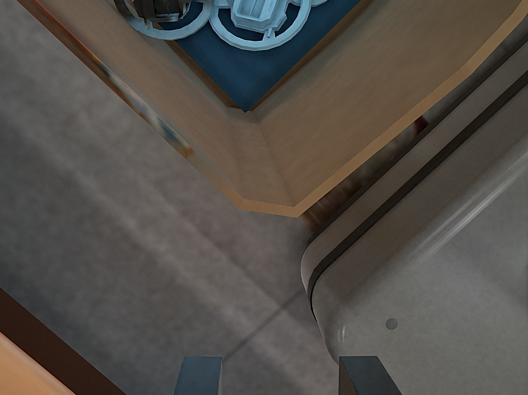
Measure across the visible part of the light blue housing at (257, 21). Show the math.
True size: about 9.7 cm
Endpoints: (209, 21), (305, 21)
Size in the image = 305 - 209 = 96 px
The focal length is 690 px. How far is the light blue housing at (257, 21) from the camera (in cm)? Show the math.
Distance = focal length * true size / size in the image = 690 * 9.7 / 96 = 69.7 cm
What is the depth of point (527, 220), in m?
0.639
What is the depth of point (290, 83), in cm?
83.5
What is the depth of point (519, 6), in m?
0.445
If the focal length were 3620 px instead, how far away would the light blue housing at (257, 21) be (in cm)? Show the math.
Distance = focal length * true size / size in the image = 3620 * 9.7 / 96 = 365.8 cm
